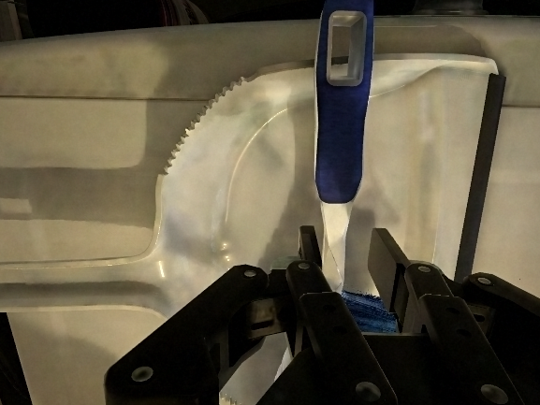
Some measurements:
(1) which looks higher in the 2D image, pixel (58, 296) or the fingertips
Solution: the fingertips
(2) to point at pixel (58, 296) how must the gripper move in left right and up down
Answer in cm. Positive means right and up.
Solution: -16.5, -5.3
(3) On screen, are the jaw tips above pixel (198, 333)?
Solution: yes
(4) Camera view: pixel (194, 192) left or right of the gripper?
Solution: left
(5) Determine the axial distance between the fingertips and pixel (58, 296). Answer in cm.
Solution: 4.1
